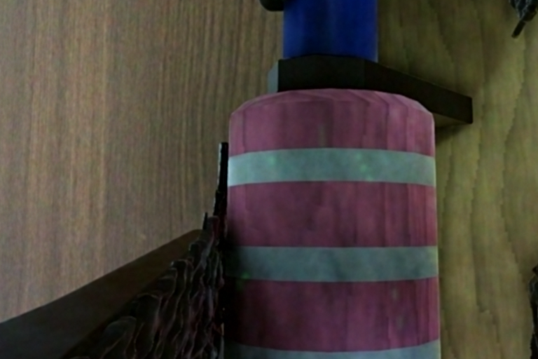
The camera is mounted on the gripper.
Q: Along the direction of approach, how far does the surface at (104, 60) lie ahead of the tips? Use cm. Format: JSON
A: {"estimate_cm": 24.2}
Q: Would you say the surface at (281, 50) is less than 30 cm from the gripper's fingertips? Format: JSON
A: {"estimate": true}
